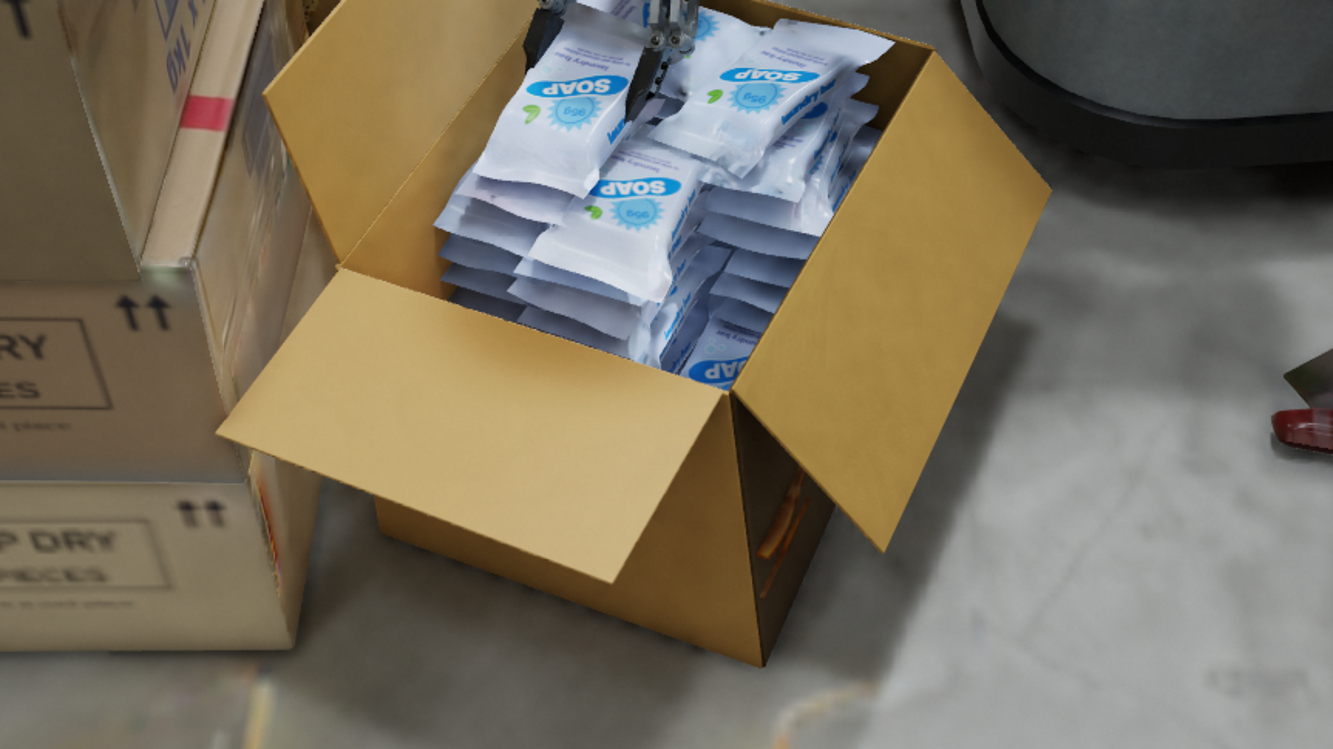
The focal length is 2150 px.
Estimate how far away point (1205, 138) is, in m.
1.585
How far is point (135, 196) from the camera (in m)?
1.108
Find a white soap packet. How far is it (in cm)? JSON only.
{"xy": [586, 93], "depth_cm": 135.1}
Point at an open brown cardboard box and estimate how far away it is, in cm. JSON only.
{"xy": [939, 243], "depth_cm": 136.1}
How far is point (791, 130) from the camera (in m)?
1.388
